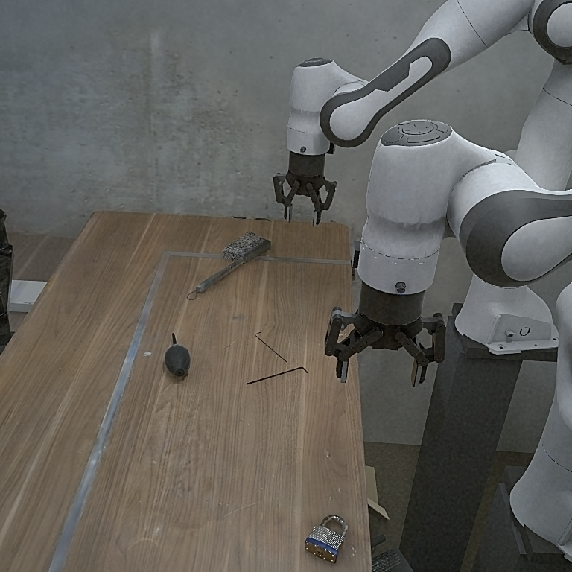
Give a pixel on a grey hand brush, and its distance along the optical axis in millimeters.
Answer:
[256, 246], 1752 millimeters

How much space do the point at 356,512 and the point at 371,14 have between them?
1.17 meters

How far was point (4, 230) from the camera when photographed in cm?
166.6

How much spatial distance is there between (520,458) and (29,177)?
187.5 centimetres

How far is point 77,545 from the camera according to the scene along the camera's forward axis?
1009 mm

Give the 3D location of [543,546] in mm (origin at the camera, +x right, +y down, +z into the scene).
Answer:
(390, 394, 1015)

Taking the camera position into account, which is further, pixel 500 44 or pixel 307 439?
pixel 500 44

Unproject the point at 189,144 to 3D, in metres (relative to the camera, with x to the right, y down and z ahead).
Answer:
(-0.265, -0.388, 1.842)

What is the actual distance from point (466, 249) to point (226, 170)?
4.271 feet

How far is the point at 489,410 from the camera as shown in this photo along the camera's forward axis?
154.0 cm

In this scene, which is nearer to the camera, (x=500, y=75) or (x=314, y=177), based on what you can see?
(x=314, y=177)

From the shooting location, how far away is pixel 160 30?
168.4 centimetres

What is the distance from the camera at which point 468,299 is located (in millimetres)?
1459

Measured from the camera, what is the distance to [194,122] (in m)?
1.81

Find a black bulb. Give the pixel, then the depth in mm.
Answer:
(177, 365), 1311 mm

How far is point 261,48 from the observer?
5.558ft

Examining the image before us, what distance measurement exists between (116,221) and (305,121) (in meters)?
0.79

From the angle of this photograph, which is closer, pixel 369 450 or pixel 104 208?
pixel 104 208

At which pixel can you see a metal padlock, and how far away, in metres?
(322, 543), 0.999 metres

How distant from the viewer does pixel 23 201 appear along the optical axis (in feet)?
6.44
